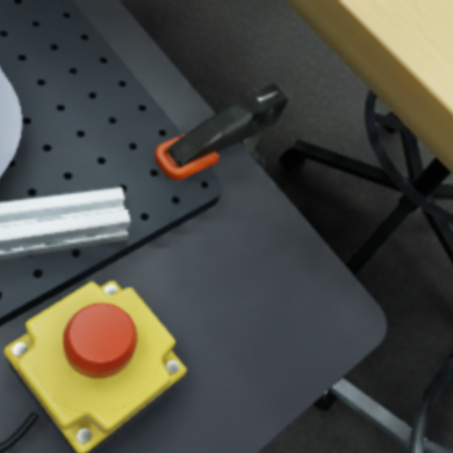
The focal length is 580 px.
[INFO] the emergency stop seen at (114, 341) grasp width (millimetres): 71
